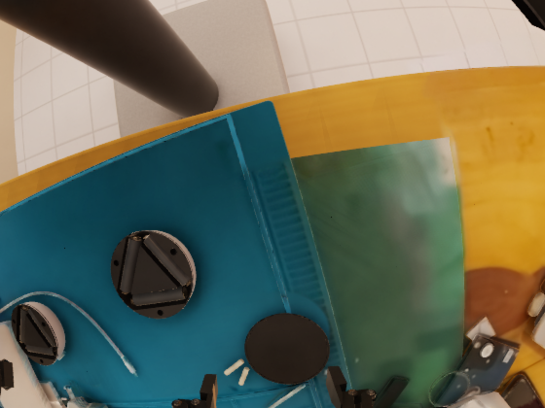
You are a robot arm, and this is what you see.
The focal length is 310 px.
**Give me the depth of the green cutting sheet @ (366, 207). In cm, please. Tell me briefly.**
The camera is 22.1 centimeters from the green cutting sheet @ (366, 207).

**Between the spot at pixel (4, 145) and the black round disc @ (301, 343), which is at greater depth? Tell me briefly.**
The spot at pixel (4, 145), by depth.

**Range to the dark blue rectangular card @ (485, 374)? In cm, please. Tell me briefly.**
Somewhere near 21.8 centimeters.

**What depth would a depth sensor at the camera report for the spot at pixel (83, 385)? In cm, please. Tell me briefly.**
Looks like 24.9 centimeters.

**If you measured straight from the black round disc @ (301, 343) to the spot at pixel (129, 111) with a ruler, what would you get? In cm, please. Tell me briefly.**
I get 76.9 centimeters.

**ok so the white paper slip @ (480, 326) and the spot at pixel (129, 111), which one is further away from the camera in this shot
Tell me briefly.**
The spot at pixel (129, 111).

